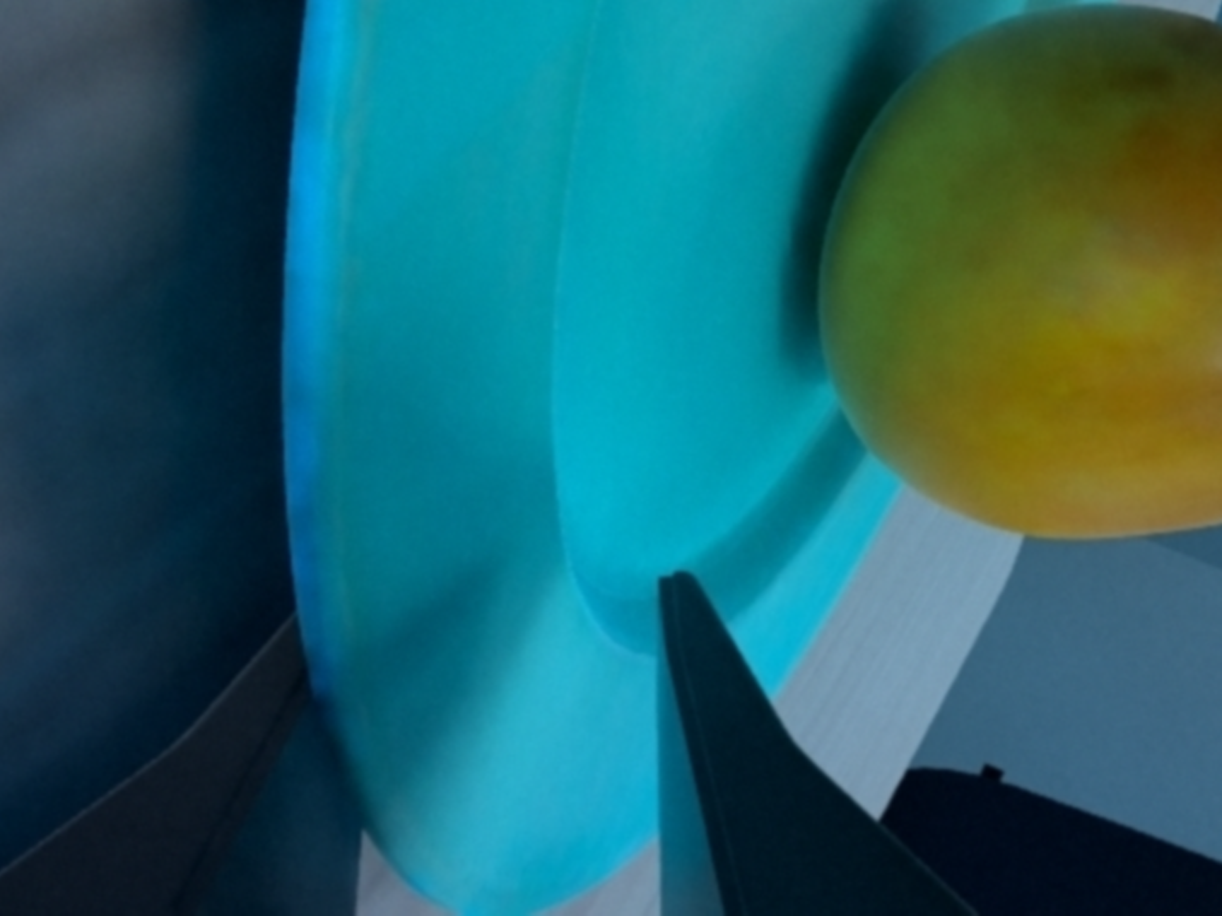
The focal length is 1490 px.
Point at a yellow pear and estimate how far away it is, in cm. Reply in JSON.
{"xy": [989, 297], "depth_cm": 16.2}
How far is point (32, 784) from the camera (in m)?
0.10
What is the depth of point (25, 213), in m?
0.08
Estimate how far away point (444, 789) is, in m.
0.12
